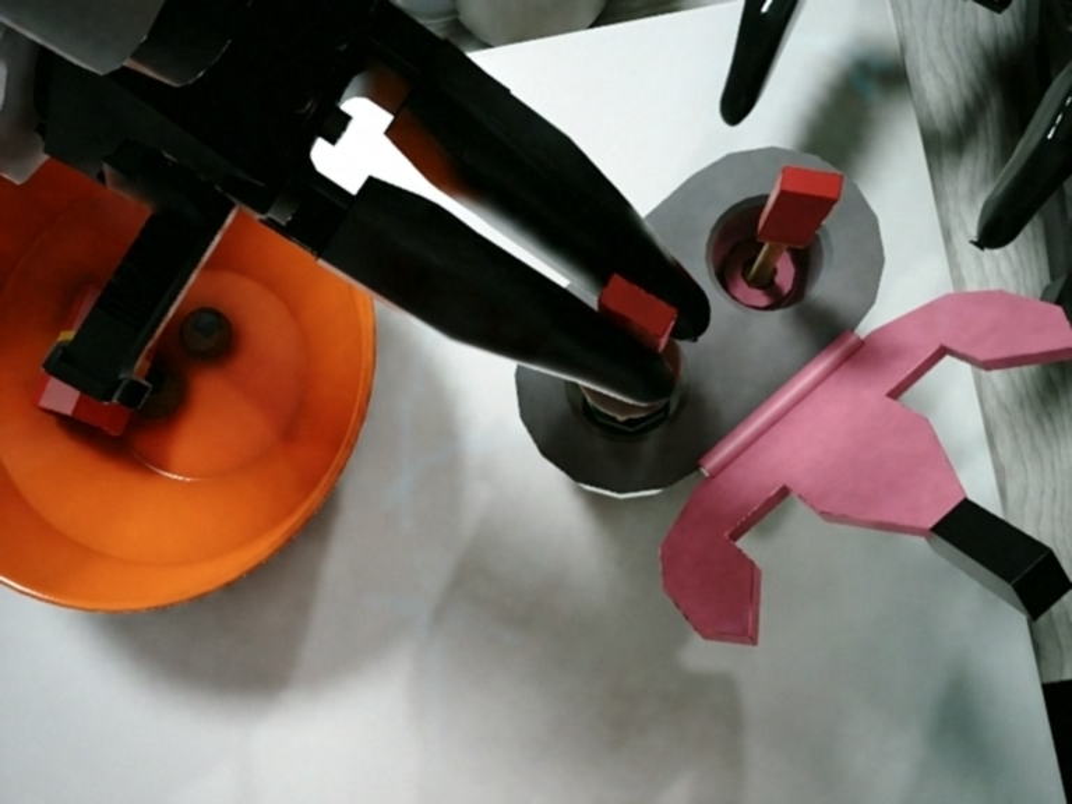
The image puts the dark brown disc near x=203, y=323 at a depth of thirty-four centimetres.
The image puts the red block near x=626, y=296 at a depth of fifteen centimetres.
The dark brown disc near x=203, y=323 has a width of two centimetres.
